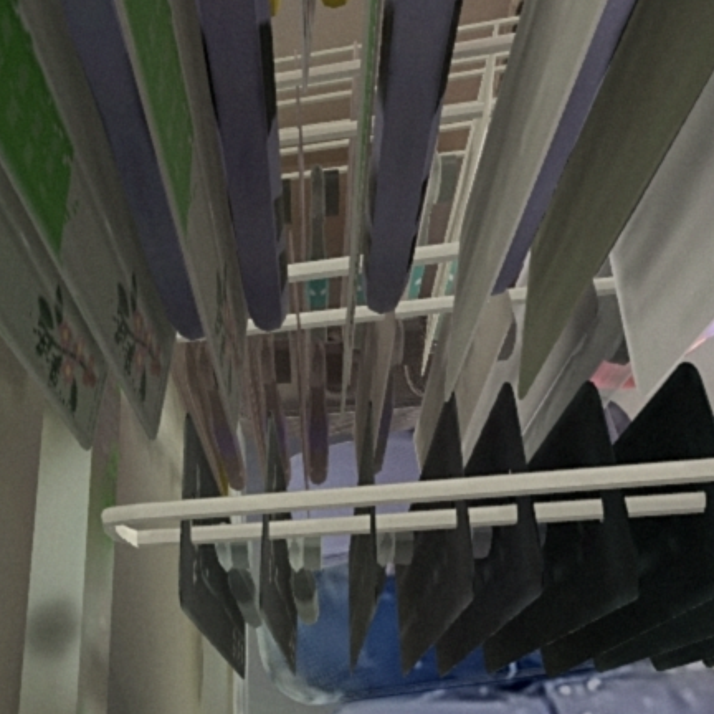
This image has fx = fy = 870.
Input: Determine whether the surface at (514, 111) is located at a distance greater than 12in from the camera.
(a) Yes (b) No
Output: b
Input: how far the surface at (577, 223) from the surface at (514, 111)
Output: 1.0in
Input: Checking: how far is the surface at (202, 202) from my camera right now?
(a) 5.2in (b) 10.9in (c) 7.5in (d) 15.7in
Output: a
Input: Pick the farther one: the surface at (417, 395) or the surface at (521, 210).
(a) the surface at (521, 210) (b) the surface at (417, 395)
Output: b
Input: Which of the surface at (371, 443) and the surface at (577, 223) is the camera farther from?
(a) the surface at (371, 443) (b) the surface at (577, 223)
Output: a
